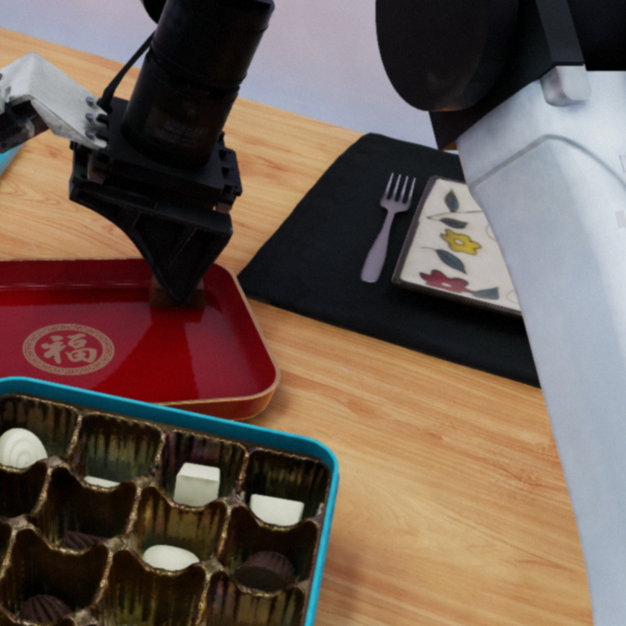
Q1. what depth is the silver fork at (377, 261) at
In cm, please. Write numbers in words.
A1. Eighty centimetres.

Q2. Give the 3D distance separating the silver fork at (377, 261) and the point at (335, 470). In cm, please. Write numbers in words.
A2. Thirty-three centimetres.

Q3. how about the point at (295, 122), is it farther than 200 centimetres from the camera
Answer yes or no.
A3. No.

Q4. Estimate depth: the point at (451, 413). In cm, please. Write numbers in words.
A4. Sixty-five centimetres.

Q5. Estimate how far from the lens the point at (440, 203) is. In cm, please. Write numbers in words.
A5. Eighty-seven centimetres.

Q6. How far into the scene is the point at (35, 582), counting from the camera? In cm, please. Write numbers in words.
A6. Forty-five centimetres.

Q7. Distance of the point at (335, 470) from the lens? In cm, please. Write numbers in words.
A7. Forty-nine centimetres.

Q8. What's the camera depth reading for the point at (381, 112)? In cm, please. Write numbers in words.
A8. One hundred seven centimetres.

